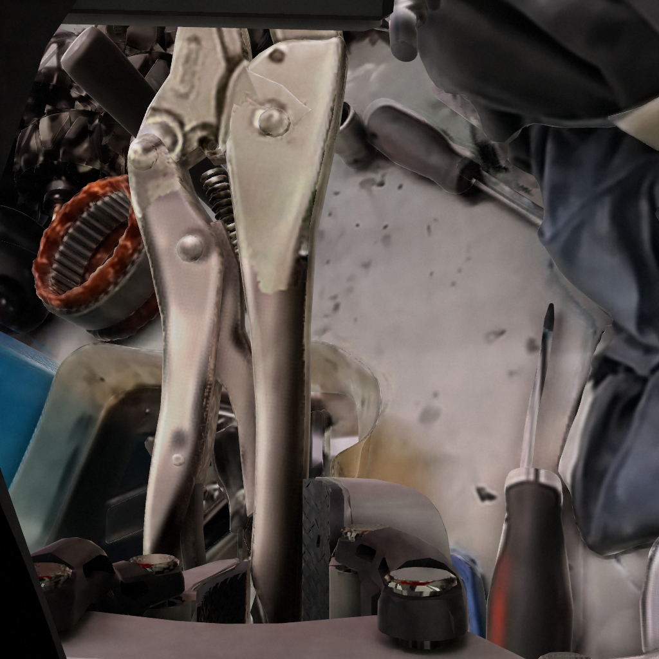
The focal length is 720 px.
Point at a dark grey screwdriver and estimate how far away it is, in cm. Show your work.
Position in the image: (378, 120)
Endpoints: (439, 185), (465, 148)
Apparent size = √((465 - 439)² + (185 - 148)²) = 45 px
Physical size ≈ 2.8 cm
Distance = focal length × physical size / apparent size = 720 × 2.8 / 45 = 44.8 cm
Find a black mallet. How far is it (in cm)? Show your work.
Position in the image: (118, 98)
Endpoints: (93, 100), (131, 63)
Apparent size = √((131 - 93)² + (100 - 63)²) = 53 px
Physical size ≈ 3.1 cm
Distance = focal length × physical size / apparent size = 720 × 3.1 / 53 = 42.1 cm
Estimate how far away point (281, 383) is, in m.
0.150
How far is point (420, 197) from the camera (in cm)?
47.7
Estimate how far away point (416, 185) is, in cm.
48.4
